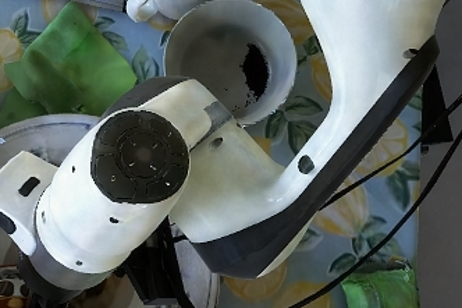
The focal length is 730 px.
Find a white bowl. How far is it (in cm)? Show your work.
Position in the image: (221, 43)
Edge pixels: (181, 19), (290, 91)
Apparent size = √((290 - 181)² + (91 - 19)²) = 131 px
True size ≈ 14.5 cm
Depth = focal length × true size / apparent size = 730 × 14.5 / 131 = 80.8 cm
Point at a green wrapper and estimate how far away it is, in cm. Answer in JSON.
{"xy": [395, 296], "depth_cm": 78.3}
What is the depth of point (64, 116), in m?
0.79
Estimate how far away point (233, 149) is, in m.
0.57
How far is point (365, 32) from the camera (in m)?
0.45
